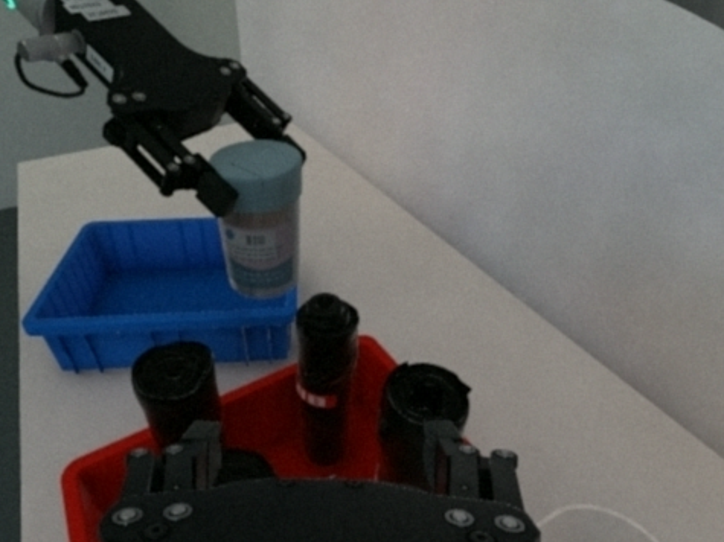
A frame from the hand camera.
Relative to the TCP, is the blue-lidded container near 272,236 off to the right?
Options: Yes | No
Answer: No
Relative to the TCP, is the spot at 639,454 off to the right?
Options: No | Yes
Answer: Yes
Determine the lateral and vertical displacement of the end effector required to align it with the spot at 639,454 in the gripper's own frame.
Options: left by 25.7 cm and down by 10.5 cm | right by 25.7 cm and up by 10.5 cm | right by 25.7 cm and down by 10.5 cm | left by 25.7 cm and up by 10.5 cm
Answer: right by 25.7 cm and down by 10.5 cm
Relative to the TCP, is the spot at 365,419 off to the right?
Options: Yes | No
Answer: Yes
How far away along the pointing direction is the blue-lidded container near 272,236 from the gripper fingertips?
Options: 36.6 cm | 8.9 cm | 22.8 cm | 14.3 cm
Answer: 8.9 cm
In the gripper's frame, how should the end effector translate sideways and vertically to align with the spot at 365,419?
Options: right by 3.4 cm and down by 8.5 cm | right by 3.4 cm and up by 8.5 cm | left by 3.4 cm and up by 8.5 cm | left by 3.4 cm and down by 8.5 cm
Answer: right by 3.4 cm and down by 8.5 cm
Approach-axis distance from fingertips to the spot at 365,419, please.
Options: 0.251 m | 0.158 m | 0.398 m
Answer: 0.251 m
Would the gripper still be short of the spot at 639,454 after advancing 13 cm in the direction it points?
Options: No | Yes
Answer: Yes
